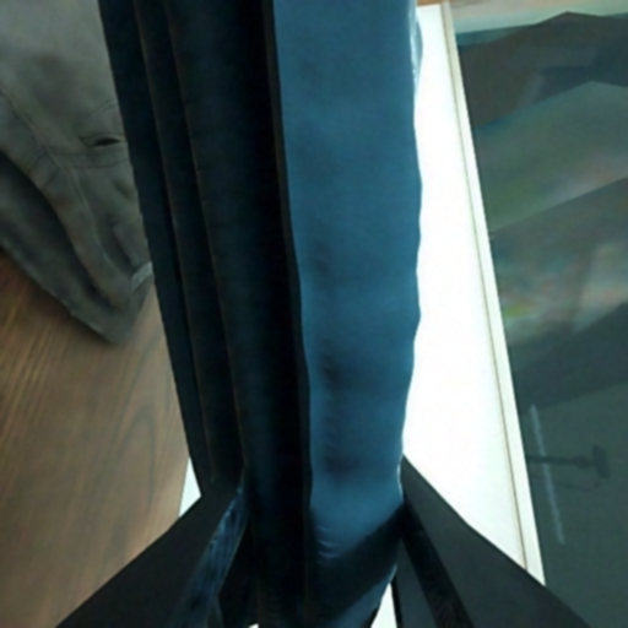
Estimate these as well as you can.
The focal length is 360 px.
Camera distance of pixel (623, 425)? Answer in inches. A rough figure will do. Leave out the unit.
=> 16
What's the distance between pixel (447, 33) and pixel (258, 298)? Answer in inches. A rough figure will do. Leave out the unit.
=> 33
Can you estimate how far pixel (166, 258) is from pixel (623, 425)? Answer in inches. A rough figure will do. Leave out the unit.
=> 21
